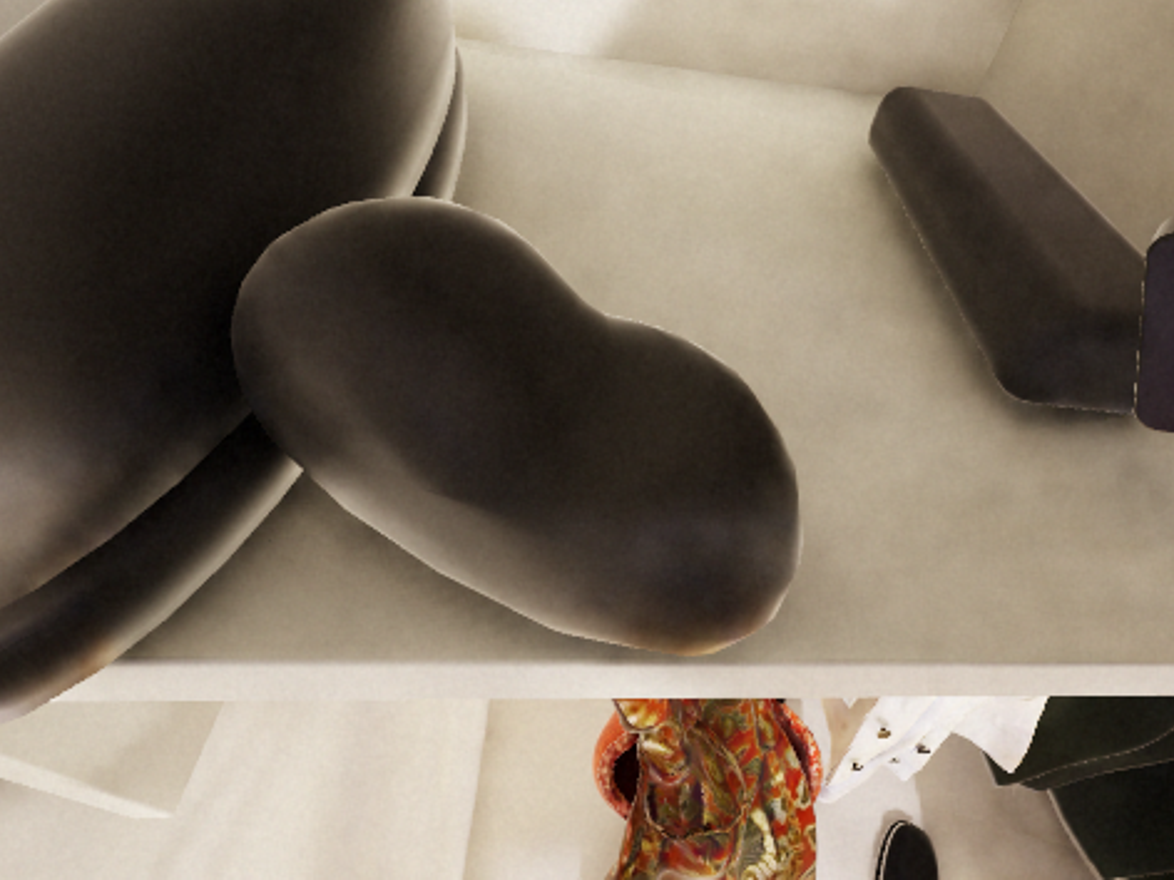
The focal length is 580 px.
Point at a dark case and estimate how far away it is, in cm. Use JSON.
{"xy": [1013, 292], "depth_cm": 15.1}
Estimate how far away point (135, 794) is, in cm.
17.5
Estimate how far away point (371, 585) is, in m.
0.100
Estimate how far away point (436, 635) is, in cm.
9.6
